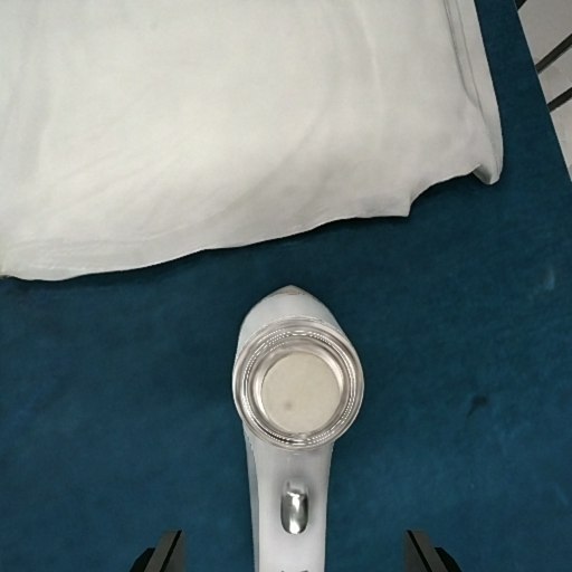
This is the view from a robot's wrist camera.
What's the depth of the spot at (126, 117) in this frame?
8.4 inches.
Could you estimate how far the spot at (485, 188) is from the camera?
The depth is 9.1 inches.
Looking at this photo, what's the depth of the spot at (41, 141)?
It's about 8.2 inches away.
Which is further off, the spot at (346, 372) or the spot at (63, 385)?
That would be the spot at (63, 385).
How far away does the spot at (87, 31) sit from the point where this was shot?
8.4 inches, roughly.
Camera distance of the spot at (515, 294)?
It's 9.0 inches away.
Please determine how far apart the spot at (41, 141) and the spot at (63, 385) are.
I get 6.7 inches.
